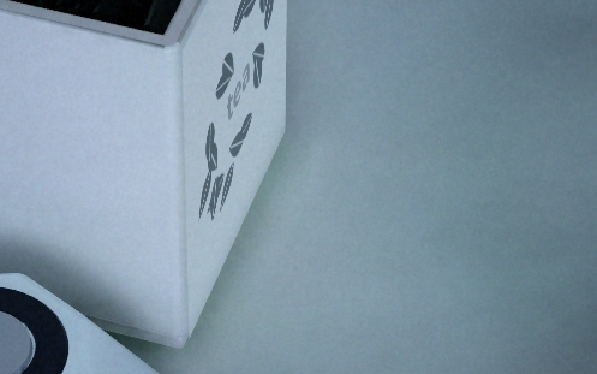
**Does the point at (x=157, y=96) lie beyond 77 cm of the camera?**
no

**Depth of the point at (x=167, y=256) from the viewer? I need it in cm. Number only.**
55

**i need the depth for the point at (x=126, y=229)
I need it in cm. Number only.**
55

